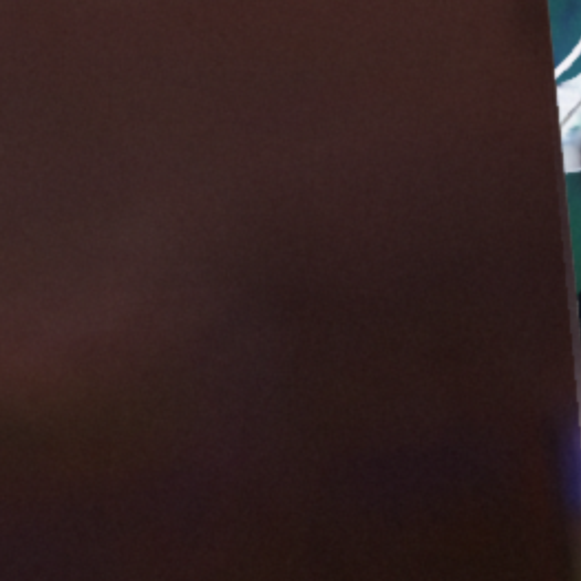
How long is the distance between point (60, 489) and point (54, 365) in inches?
0.52

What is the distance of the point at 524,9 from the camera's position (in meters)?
0.118

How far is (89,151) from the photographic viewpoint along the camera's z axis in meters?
0.115

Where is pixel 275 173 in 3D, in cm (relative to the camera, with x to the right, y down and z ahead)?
(-0.2, -1.3, 11.4)

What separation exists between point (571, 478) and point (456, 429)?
1.4 centimetres

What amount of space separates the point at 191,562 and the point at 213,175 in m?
0.043

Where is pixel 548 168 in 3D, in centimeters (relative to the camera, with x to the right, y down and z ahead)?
(3.0, -1.4, 11.3)

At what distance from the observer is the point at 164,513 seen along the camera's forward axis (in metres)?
0.104

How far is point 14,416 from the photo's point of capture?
4.24 inches

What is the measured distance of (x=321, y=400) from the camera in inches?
4.20

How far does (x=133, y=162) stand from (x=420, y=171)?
0.033m

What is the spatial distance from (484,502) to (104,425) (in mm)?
42

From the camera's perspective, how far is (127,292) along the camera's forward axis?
111 mm

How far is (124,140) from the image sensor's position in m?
0.116

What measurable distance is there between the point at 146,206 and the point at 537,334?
4.6 cm

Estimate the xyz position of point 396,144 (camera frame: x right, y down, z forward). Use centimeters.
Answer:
(1.2, -1.7, 11.4)

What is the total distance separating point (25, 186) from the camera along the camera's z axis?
0.376 feet

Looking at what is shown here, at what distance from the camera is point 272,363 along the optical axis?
108 millimetres
